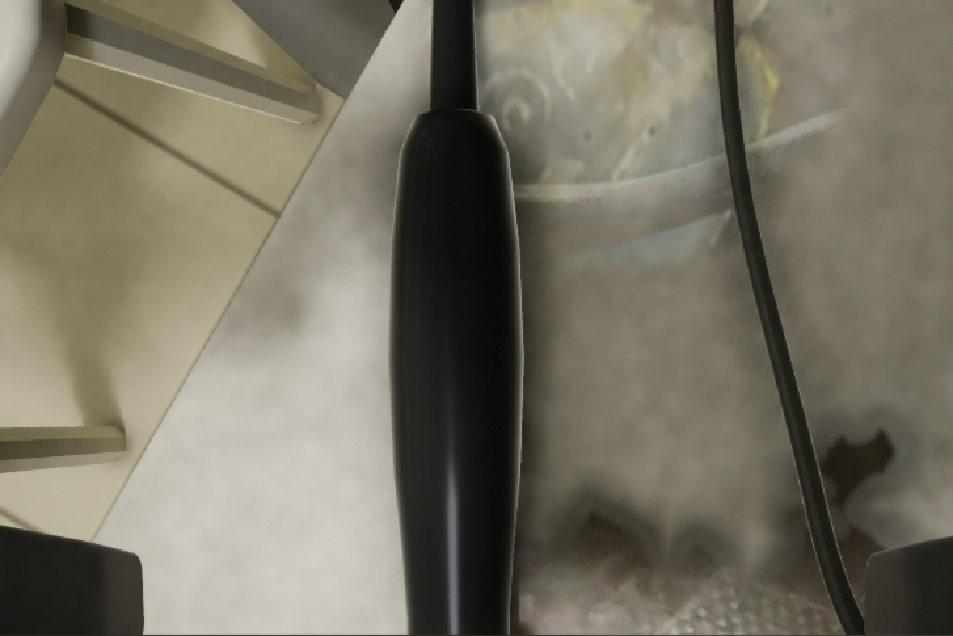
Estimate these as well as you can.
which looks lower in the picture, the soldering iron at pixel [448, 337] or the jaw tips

the jaw tips

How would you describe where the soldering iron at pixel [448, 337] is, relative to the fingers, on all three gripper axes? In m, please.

0.009 m left, 0.025 m up, 0.057 m forward

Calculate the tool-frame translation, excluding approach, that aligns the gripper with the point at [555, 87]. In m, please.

0.009 m right, 0.069 m up

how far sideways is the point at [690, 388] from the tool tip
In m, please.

0.035 m right

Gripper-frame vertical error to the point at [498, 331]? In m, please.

0.026 m up

